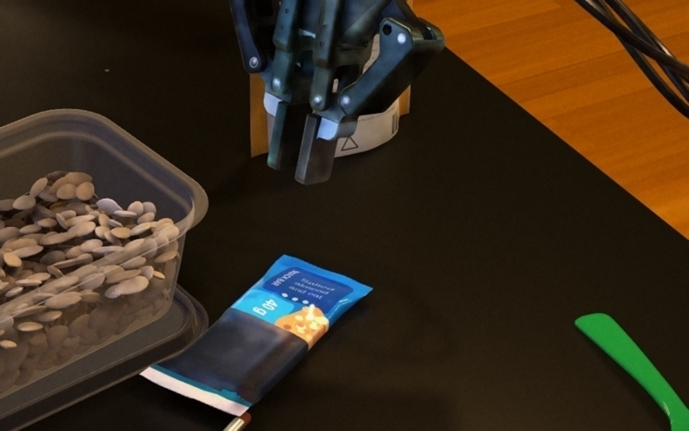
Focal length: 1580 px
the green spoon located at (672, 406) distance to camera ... 33.3 in.
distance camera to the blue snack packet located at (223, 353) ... 33.6 in.
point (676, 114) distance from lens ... 99.5 in.
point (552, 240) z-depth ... 38.5 in.
